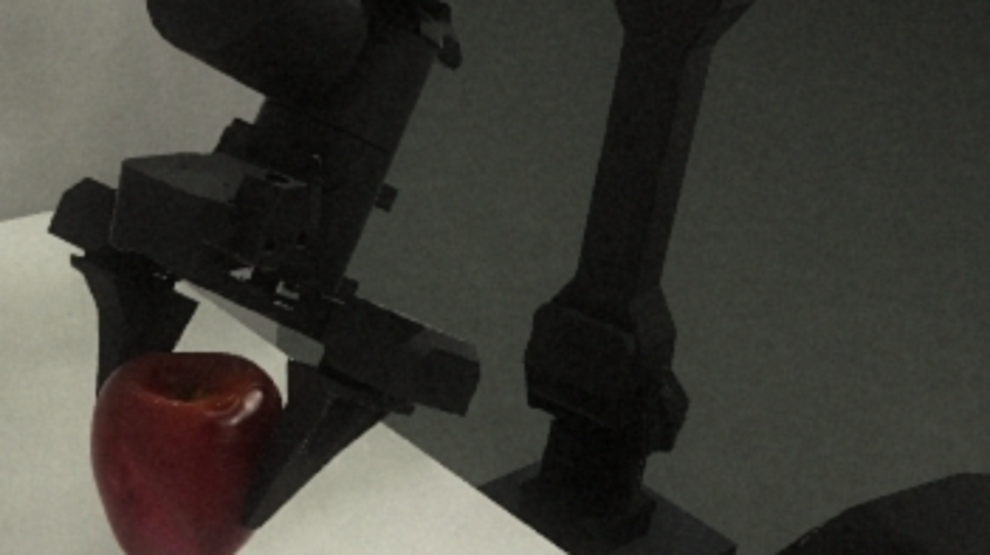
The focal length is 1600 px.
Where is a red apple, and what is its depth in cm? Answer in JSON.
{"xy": [196, 409], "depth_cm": 61.1}
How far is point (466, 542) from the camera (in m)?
0.81
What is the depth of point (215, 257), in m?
0.57
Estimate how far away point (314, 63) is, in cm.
57.6
